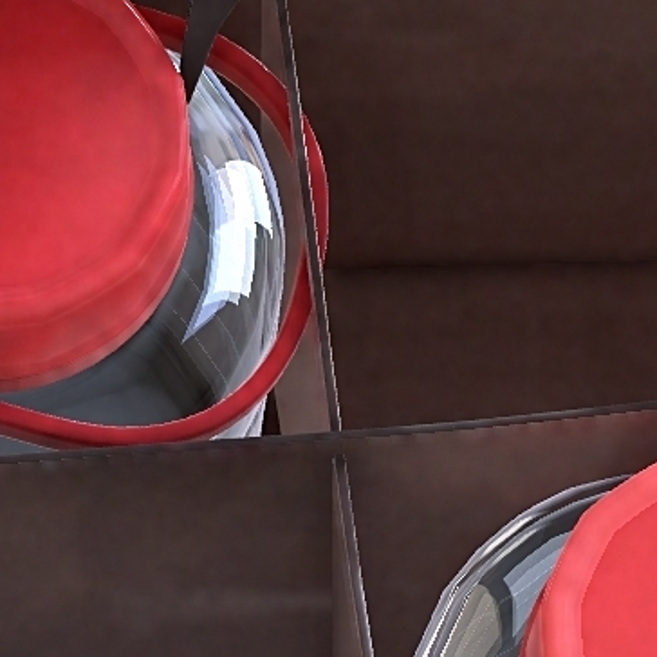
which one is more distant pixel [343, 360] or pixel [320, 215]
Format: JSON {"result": "pixel [343, 360]"}
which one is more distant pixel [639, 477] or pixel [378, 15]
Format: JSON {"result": "pixel [378, 15]"}
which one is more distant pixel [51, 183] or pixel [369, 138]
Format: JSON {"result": "pixel [369, 138]"}
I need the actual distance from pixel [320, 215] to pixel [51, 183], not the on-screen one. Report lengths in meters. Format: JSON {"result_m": 0.09}
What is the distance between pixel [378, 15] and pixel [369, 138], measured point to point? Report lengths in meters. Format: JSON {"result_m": 0.07}
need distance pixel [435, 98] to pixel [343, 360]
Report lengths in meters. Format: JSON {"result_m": 0.11}
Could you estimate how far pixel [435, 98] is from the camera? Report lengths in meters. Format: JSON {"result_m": 1.41}
